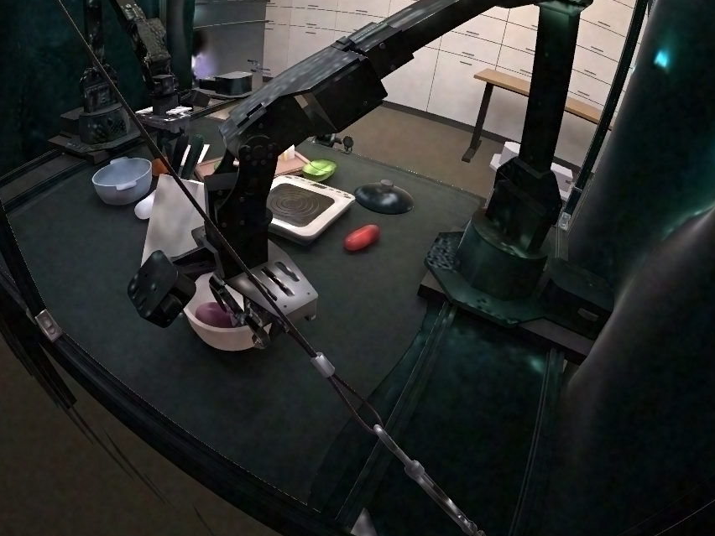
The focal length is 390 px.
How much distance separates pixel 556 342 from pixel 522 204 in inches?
7.50

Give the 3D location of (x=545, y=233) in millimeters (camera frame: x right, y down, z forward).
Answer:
(251, -48, 483)

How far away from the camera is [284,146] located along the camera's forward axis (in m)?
0.269

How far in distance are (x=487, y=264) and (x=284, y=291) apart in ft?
0.938

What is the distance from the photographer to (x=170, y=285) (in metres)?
0.265

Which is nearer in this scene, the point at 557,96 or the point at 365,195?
the point at 557,96

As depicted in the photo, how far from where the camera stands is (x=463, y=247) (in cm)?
53.7

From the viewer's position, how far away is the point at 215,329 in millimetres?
391

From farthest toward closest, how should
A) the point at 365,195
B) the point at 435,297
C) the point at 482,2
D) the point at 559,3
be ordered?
1. the point at 365,195
2. the point at 435,297
3. the point at 559,3
4. the point at 482,2

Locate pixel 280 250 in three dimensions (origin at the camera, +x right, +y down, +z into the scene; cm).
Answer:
(-7.2, -1.7, 36.1)

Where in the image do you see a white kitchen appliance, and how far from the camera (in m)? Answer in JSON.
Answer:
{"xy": [319, 202], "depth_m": 0.653}

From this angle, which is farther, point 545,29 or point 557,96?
point 557,96

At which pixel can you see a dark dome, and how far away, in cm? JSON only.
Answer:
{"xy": [394, 195], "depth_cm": 74.2}

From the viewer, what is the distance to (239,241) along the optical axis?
1.004ft

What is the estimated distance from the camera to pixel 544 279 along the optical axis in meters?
0.539

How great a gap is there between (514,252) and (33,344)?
1206 millimetres

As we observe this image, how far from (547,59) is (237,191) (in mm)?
346

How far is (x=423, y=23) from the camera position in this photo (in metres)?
0.250

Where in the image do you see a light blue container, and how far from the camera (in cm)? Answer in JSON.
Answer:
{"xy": [125, 180], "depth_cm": 70.1}

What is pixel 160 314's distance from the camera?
272 millimetres

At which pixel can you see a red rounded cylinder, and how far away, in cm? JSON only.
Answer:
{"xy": [360, 238], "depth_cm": 60.6}
